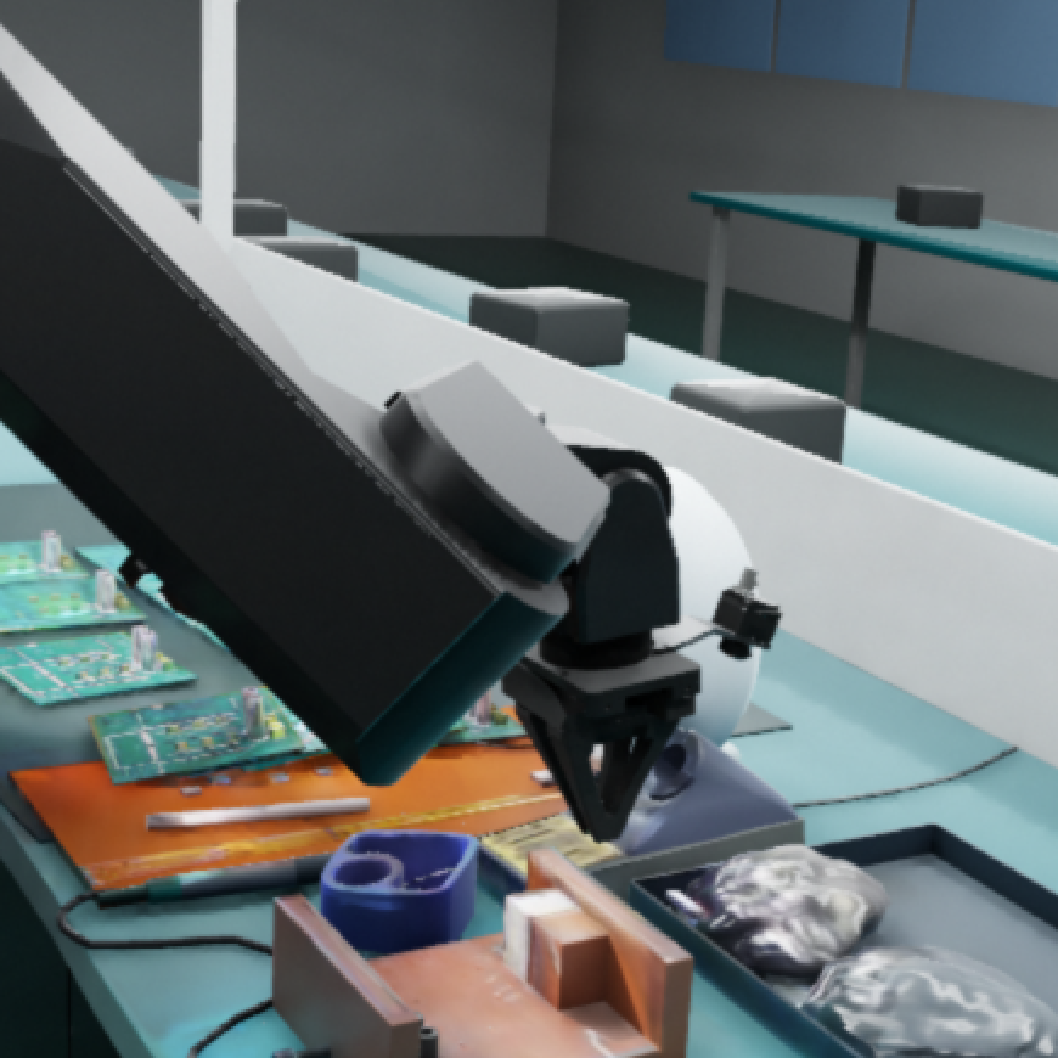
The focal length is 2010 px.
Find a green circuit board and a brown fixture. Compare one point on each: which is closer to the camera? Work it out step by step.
Green circuit board: pixel (205, 745), depth ≈ 133.1 cm
Brown fixture: pixel (482, 1017), depth ≈ 101.3 cm
Comparison: 101.3 < 133.1
Answer: brown fixture
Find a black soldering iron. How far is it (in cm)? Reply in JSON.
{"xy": [207, 886], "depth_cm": 114.1}
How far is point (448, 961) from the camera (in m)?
1.07
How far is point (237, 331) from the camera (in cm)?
64.0
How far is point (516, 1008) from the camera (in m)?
1.03
